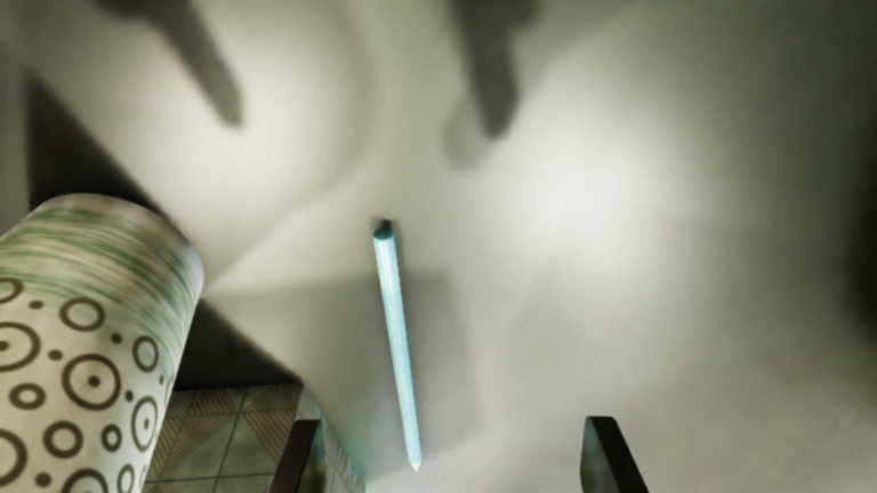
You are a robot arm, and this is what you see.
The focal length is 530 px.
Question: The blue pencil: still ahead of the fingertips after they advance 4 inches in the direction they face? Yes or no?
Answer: no

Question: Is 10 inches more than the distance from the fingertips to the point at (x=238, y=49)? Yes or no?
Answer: yes

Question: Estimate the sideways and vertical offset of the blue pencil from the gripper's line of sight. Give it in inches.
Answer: The move is 0.9 inches left and 1.4 inches up.

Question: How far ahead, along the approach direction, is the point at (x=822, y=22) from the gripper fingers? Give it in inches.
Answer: 1.2 inches or so.

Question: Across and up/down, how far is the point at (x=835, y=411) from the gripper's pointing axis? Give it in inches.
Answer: The alignment correction needed for the point at (x=835, y=411) in the gripper frame is 7.2 inches right and 2.7 inches down.

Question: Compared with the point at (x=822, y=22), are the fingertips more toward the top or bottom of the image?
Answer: The fingertips are closer to the bottom edge than the point at (x=822, y=22).

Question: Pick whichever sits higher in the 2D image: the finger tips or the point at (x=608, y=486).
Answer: In the 2D image, the finger tips appear higher than the point at (x=608, y=486).

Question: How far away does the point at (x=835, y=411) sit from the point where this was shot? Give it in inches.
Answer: Around 10.0 inches.

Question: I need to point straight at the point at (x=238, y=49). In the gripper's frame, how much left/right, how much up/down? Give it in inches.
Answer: The sideways and vertical offset from the gripper's axis to the point at (x=238, y=49) is 2.3 inches left and 3.7 inches up.

